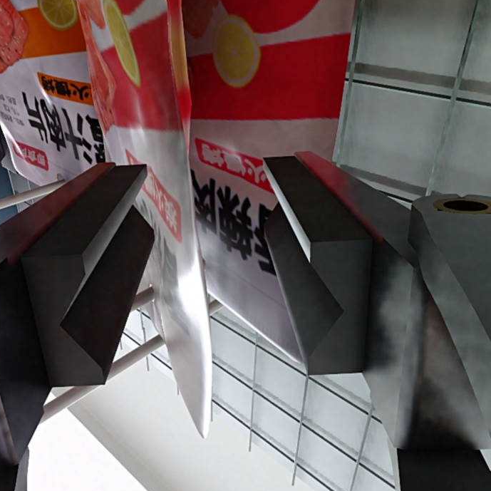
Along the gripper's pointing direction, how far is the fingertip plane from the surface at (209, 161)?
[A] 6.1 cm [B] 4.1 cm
[A] 6.1 cm
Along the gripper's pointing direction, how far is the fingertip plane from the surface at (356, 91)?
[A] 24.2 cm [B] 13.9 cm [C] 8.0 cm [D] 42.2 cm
[B] 13.9 cm
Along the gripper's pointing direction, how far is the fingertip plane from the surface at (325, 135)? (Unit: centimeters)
1.7 cm
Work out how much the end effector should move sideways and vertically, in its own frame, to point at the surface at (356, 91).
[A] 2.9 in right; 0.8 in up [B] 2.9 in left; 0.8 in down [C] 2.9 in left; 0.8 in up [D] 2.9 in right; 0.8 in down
[A] 2.9 in right; 0.8 in up
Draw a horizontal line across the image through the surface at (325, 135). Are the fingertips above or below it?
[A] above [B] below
[B] below
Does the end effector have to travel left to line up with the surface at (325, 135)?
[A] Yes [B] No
[B] No
